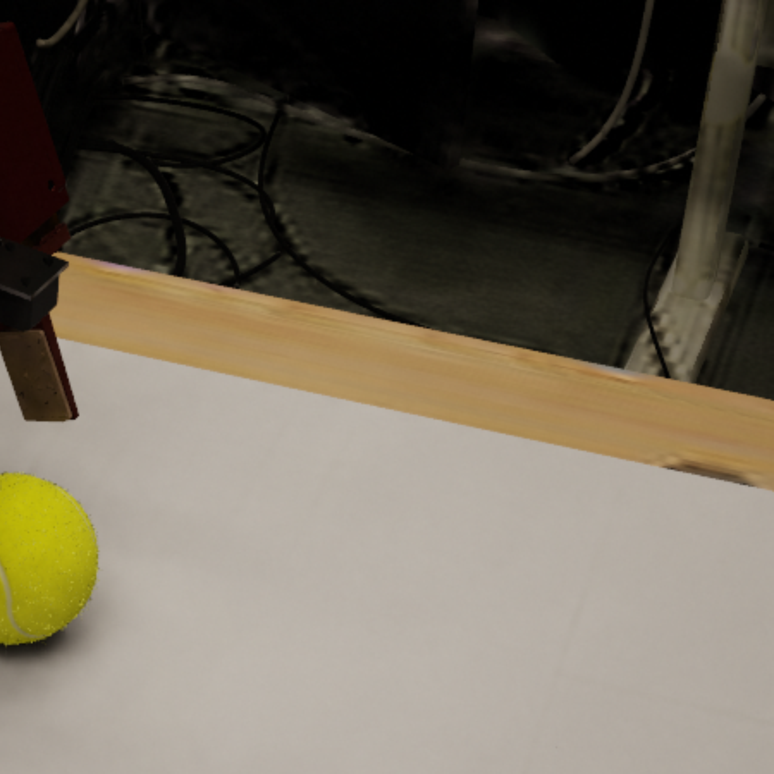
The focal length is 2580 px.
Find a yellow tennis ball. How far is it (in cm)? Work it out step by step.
Pixel: (28, 594)
Opposite edges: (13, 469), (13, 646)
Span in pixels = 646 − 469 = 177 px
Real span ≈ 6.8 cm
Depth = focal length × real span / span in pixels = 2580 × 6.8 / 177 = 99.1 cm
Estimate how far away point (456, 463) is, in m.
1.11
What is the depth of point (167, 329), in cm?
122.9
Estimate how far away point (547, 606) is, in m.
1.04
